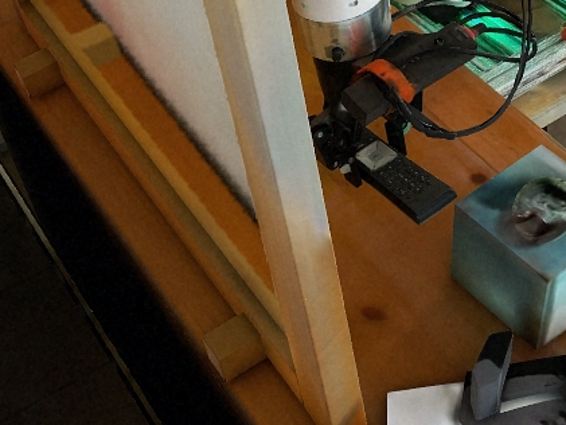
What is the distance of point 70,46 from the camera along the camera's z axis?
5.399 ft

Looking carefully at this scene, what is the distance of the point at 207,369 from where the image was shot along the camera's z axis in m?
1.401

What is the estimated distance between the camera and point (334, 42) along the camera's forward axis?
44.99 inches

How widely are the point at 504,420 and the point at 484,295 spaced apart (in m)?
0.160

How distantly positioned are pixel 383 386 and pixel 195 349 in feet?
0.772

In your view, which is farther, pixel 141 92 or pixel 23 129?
pixel 23 129

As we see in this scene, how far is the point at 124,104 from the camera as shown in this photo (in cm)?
149.4

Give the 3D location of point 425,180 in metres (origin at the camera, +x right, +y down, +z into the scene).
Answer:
(0.142, -0.032, 1.257)

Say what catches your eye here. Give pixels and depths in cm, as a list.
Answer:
- black remote (428, 190): 124.7 cm
- blue tissue box (520, 246): 122.9 cm

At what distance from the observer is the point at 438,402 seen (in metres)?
1.257

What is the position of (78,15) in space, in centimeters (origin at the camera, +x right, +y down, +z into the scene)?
(-24.4, -23.5, 148.7)

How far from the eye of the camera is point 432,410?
4.106ft

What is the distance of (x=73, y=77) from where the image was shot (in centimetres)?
164.0

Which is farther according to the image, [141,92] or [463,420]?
[141,92]

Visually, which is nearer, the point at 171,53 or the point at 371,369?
the point at 171,53

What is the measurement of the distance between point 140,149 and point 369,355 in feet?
1.304

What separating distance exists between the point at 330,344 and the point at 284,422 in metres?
0.189

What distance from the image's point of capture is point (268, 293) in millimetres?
1276
